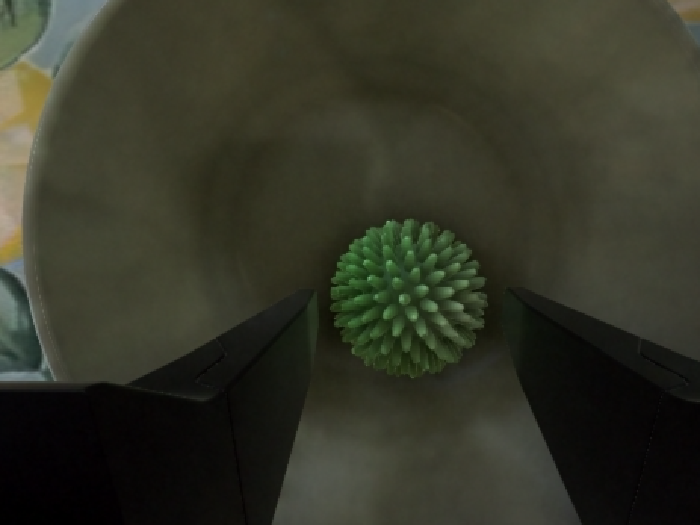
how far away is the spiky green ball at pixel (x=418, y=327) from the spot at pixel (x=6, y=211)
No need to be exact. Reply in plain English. The spot at pixel (x=6, y=211) and the spiky green ball at pixel (x=418, y=327) sit about 15 cm from each other.
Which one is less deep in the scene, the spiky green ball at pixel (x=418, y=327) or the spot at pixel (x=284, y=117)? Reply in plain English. Of the spiky green ball at pixel (x=418, y=327) and the spot at pixel (x=284, y=117), the one in front from the camera's view is the spiky green ball at pixel (x=418, y=327).
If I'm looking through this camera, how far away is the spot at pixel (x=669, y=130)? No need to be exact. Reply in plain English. In this image, the depth of the spot at pixel (x=669, y=130) is roughly 9 cm.
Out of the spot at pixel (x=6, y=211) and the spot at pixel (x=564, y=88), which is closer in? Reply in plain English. Comparing the spot at pixel (x=6, y=211) with the spot at pixel (x=564, y=88), the nearer to the camera is the spot at pixel (x=564, y=88).
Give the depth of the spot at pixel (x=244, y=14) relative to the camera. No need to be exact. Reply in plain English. The estimated depth of the spot at pixel (x=244, y=14) from the camera is 10 cm.
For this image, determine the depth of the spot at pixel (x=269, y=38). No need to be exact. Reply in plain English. The z-distance from the camera to the spot at pixel (x=269, y=38) is 12 cm.
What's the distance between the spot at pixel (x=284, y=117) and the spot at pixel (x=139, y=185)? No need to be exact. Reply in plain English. The direct distance between the spot at pixel (x=284, y=117) and the spot at pixel (x=139, y=185) works out to 5 cm.
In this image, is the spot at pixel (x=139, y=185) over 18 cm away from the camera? no
